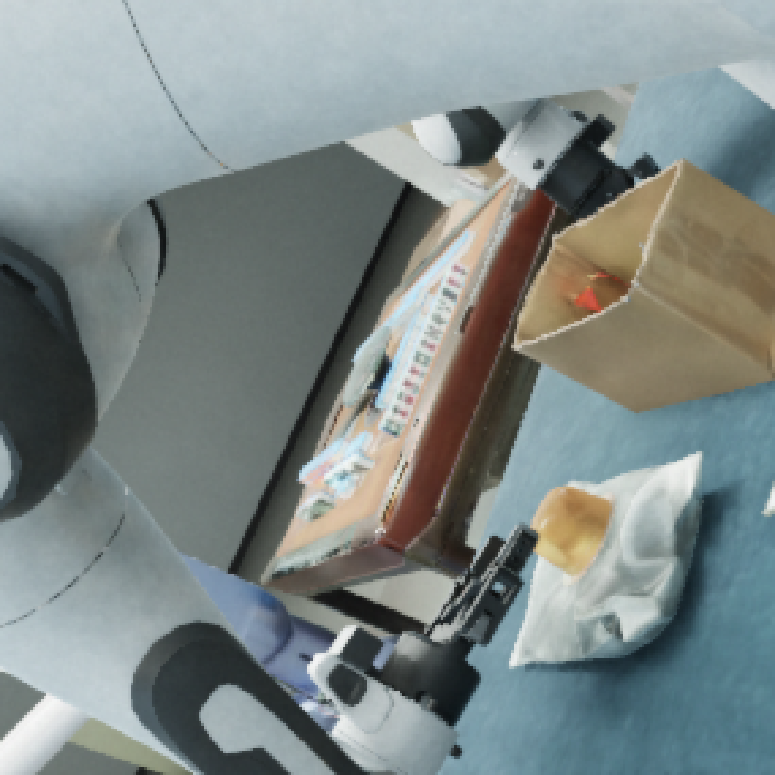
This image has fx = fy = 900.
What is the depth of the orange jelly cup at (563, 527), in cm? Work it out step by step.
Physical size ≈ 6.6 cm
Edge pixels: (535, 513), (600, 545)
Apparent size = sqrt((600 - 535)^2 + (545 - 513)^2) = 72 px
Depth = focal length * physical size / apparent size = 900 * 6.6 / 72 = 82.5 cm
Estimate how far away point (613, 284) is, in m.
0.956
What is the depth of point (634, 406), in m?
0.937
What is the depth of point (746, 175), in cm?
98.7
